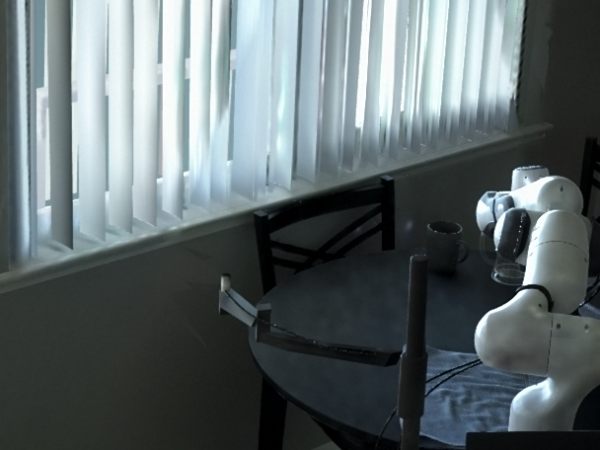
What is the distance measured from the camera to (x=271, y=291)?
395.5cm

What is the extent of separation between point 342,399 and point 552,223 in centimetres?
70.2

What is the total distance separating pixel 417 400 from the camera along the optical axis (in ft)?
8.67

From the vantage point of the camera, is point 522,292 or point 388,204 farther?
point 388,204

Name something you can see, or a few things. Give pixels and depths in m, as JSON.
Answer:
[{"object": "dark gray mug", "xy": [444, 261], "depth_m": 4.088}, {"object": "chair", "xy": [276, 222], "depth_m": 4.110}]

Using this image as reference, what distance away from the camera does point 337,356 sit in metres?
2.67

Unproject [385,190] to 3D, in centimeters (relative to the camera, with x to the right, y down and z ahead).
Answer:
(22.2, -8.8, 430.4)

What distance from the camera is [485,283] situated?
13.335 ft

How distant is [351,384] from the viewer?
353.3 centimetres

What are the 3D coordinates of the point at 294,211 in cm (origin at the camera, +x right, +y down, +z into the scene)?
(-1.4, -3.4, 416.8)

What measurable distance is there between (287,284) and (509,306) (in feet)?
3.92

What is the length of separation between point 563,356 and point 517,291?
0.16 m

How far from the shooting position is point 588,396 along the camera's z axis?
11.613ft

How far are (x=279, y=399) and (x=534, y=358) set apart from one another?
3.661 ft

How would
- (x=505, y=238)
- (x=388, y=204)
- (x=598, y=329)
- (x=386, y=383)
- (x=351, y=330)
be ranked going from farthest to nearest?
(x=388, y=204), (x=351, y=330), (x=386, y=383), (x=505, y=238), (x=598, y=329)

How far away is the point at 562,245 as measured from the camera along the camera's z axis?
2.95 m

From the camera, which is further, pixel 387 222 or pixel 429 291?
pixel 387 222

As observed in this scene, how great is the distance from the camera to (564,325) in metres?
2.82
